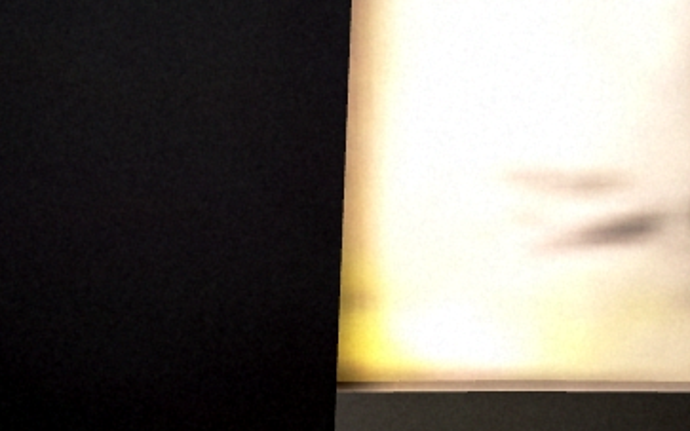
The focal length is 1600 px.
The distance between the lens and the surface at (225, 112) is 11 in.
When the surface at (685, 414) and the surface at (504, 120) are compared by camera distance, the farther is the surface at (685, 414).
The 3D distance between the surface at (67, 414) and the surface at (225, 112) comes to 3 in.
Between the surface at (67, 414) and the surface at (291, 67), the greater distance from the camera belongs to the surface at (67, 414).
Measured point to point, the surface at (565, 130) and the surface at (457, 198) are 1 in apart.
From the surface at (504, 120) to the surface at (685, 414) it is 47 in.
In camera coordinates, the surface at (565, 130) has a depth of 11 in.
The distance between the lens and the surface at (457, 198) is 11 in.
